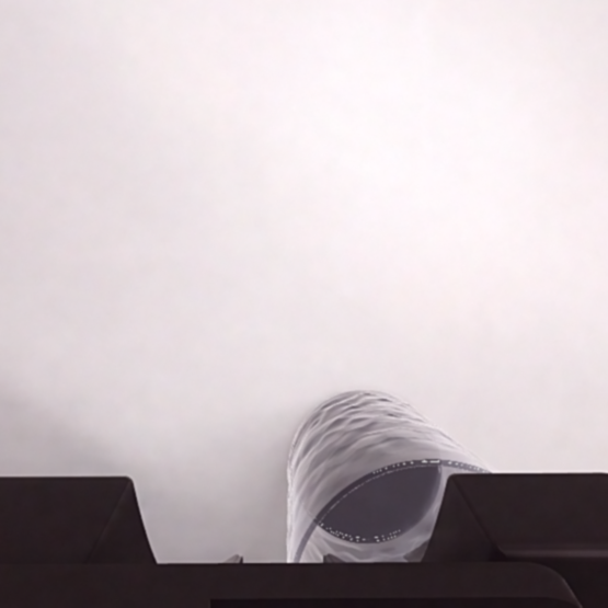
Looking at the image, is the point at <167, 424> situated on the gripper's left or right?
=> Pretty sure it's left.
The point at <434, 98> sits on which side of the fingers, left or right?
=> Looks like right.
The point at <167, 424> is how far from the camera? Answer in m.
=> The camera is 0.220 meters from the point at <167, 424>.
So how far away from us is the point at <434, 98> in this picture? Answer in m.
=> 0.220 meters from the camera.
